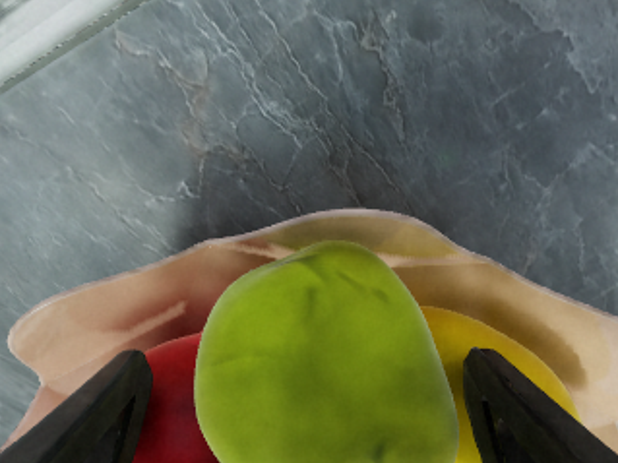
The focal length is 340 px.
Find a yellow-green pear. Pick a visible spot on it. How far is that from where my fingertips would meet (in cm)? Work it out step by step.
Where the fingertips would meet: pixel (303, 371), depth ≈ 9.4 cm
Yellow-green pear: pixel (334, 339), depth ≈ 6.8 cm
Ahead = object depth - fingertip depth = 6.8 - 9.4 = -2.6 cm
Right of the fingertips ≈ 0.5 cm
Down from the fingertips ≈ -1.9 cm
Total distance = sqrt(ahead^2 + right^2 + down^2) = sqrt((-2.6)^2 + 0.5^2 + (-1.9)^2) = 3.3 cm
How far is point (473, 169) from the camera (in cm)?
14.8
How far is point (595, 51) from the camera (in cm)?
13.2
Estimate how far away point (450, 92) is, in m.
0.138
